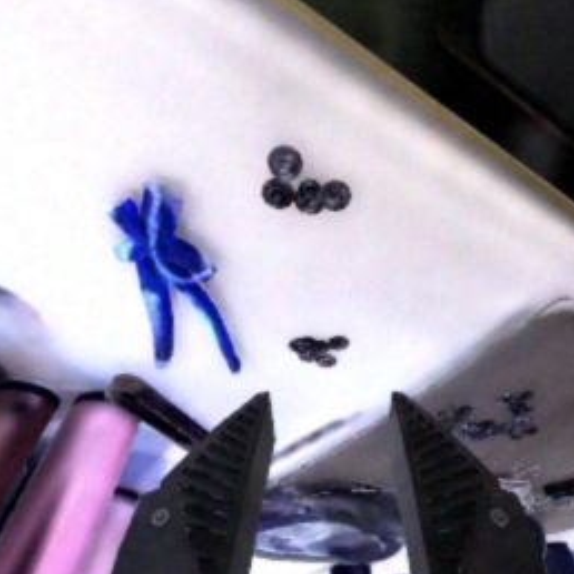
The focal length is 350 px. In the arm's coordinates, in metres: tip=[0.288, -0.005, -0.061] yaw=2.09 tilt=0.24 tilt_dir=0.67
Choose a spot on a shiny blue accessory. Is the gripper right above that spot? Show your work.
Shiny blue accessory: at (139, 223)
Going straight down, the gripper lands at: (328, 348)
Gap right in the picture: about -0.060 m
Gap up in the picture: about 0.071 m
Picture right, in the arm's axes = (cos(yaw), sin(yaw)) = (cos(2.09), sin(2.09)) = (-0.496, 0.868)
Picture up, in the arm's axes = (-sin(yaw), cos(yaw)) = (-0.868, -0.496)
Move = gap right * picture right + gap up * picture up = -0.060 * (-0.496, 0.868) + 0.071 * (-0.868, -0.496) = (-0.032, -0.087) m
New position = tip + move = (0.288, -0.005) + (-0.032, -0.087) = (0.256, -0.092) m
Distance to move = sqrt((-0.032)^2 + (-0.087)^2) = 0.093 m
Lined up (within 0.02 m)? 0.093 >= 0.02, so no
